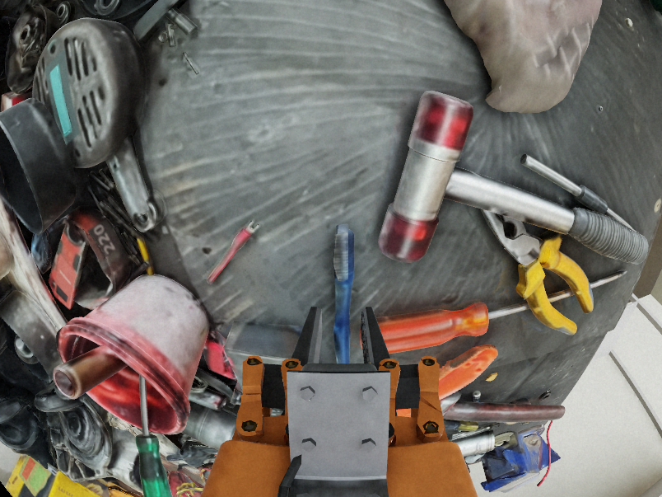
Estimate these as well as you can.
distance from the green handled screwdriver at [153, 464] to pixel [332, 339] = 0.197 meters
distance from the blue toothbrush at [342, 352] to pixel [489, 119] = 0.211 meters
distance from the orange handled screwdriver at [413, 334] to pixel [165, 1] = 0.286 meters
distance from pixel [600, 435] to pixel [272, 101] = 2.106 meters
